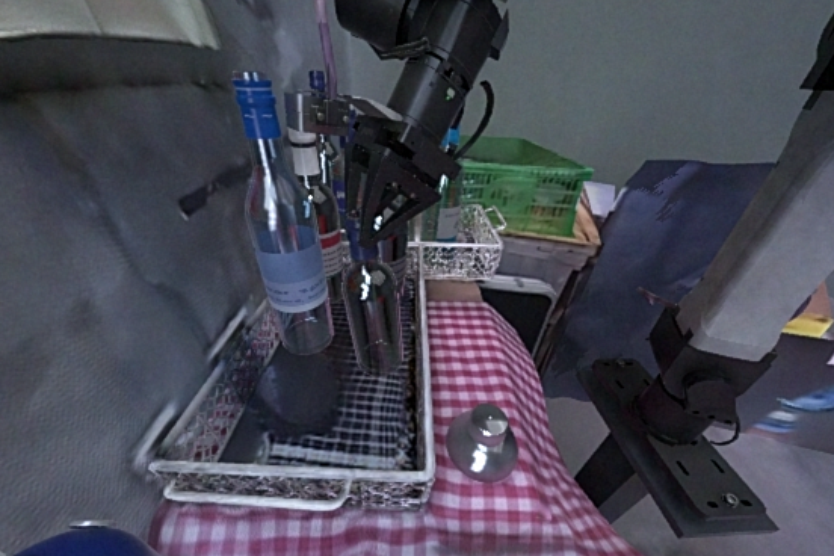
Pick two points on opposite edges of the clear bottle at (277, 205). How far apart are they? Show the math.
Actual size ~ 31.2 cm
Endpoints: (244, 71), (315, 353)
Size in pixels = sqrt((315 - 244)**2 + (353 - 71)**2) = 291 px
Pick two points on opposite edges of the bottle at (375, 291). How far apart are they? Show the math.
Actual size ~ 5.6 cm
Endpoints: (343, 296), (397, 289)
Size in pixels = sqrt((397 - 343)**2 + (296 - 289)**2) = 54 px
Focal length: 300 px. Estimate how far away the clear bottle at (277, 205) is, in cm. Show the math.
Distance from the camera = focal length * actual size / size in pixels = 300 * 31.2 / 291 = 32.2 cm
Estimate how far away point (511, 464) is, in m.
0.302
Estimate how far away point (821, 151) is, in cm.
19.4
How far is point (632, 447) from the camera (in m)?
0.376
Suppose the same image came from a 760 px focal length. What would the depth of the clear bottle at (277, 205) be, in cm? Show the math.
Distance from the camera = focal length * actual size / size in pixels = 760 * 31.2 / 291 = 81.5 cm
